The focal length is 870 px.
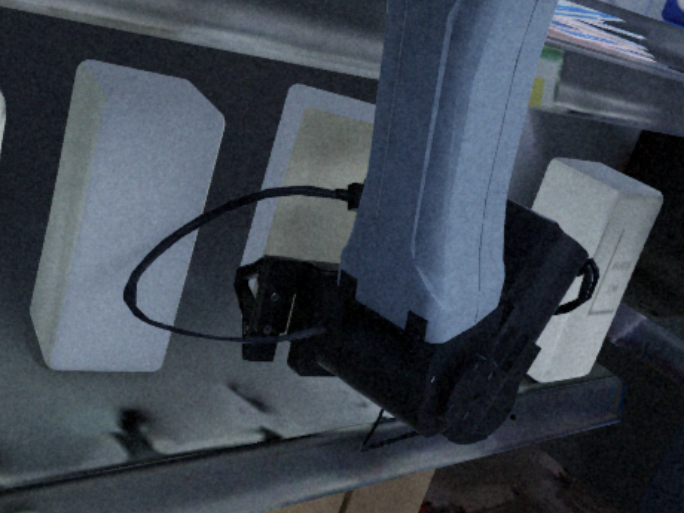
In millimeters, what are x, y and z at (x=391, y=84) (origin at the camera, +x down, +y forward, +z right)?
(-66, 334, 19)

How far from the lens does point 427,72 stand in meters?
0.318

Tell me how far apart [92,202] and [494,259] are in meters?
0.216

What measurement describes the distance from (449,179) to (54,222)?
0.273m

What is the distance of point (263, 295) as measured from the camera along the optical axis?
0.522 meters

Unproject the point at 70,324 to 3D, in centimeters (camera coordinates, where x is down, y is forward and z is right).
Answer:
(3.8, 49.0, -14.8)

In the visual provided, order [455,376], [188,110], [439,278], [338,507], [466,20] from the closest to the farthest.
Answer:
1. [466,20]
2. [439,278]
3. [455,376]
4. [188,110]
5. [338,507]

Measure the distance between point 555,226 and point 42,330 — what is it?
0.295 metres

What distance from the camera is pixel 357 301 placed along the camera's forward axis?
388 mm

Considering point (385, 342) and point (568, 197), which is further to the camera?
point (568, 197)

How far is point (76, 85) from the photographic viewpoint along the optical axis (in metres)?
0.492

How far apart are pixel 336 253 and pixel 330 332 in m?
0.205

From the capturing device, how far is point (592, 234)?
0.637m

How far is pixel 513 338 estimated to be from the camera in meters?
0.456

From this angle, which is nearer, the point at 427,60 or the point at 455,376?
the point at 427,60

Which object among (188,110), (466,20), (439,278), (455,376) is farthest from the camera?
(188,110)

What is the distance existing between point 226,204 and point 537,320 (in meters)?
0.179

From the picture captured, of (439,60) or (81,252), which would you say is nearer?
(439,60)

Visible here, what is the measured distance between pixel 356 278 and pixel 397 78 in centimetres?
9.6

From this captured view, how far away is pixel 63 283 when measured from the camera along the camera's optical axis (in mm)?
483

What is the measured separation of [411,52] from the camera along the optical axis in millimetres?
320

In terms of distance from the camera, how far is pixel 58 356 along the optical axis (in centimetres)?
49.7

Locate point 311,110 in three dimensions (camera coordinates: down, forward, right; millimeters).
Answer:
(-94, 568, -19)
